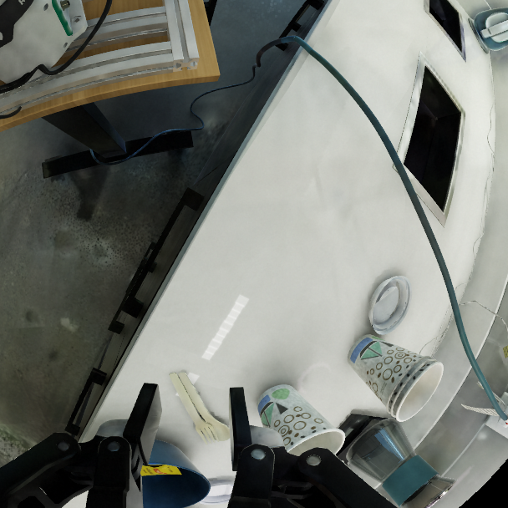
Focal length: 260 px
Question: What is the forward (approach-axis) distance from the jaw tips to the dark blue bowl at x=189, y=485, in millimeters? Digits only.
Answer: 121

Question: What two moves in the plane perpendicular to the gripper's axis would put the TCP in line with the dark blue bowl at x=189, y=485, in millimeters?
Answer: 32 left, 340 down

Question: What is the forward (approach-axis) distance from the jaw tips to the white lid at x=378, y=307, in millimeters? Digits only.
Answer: 211

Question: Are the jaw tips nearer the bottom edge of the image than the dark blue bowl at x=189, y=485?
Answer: no

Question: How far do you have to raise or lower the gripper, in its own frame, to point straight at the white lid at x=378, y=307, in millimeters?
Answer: 60 down

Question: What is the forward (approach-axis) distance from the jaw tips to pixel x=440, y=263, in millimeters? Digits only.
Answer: 98

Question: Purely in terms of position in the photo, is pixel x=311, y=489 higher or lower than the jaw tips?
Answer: lower

